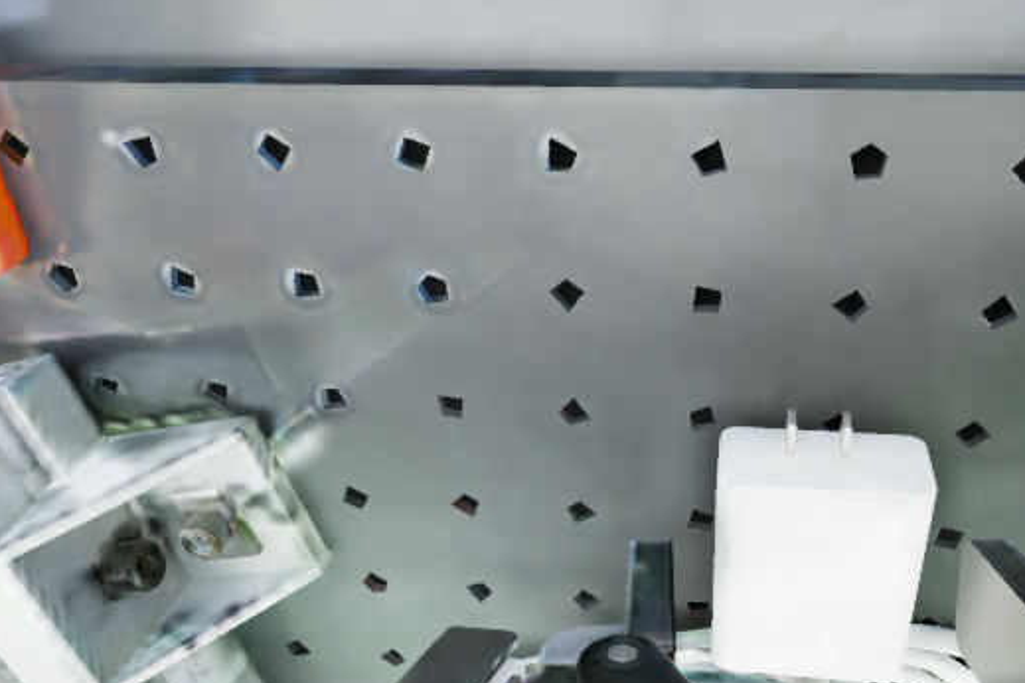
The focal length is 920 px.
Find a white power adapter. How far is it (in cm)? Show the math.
Pixel: (808, 595)
Edge pixels: (715, 549), (922, 565)
Size in the image = sqrt((922 - 715)**2 + (565 - 549)**2) = 208 px
True size ~ 3.7 cm
Distance from the camera = focal length * true size / size in the image = 920 * 3.7 / 208 = 16.4 cm
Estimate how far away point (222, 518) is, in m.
0.19
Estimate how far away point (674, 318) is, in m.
0.17
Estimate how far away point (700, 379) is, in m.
0.17
